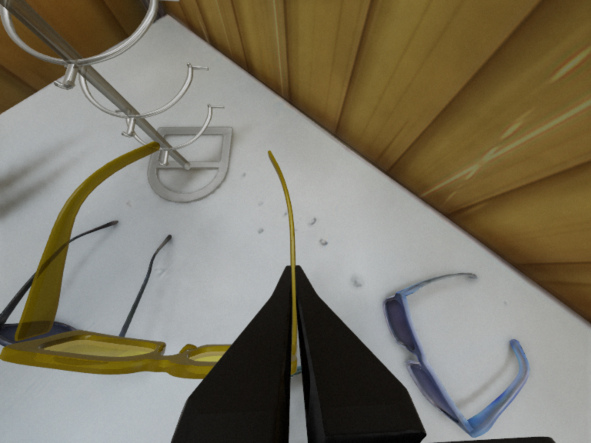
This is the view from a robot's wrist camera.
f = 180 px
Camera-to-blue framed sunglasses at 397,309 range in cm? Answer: Depth: 22.7 cm.
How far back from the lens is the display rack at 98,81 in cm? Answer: I'd say 16.4 cm.
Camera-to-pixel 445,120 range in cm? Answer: Somewhere near 20.0 cm.
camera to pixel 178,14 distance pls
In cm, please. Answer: About 40.9 cm from the camera.
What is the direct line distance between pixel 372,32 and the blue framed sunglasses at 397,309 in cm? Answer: My estimate is 31.2 cm.
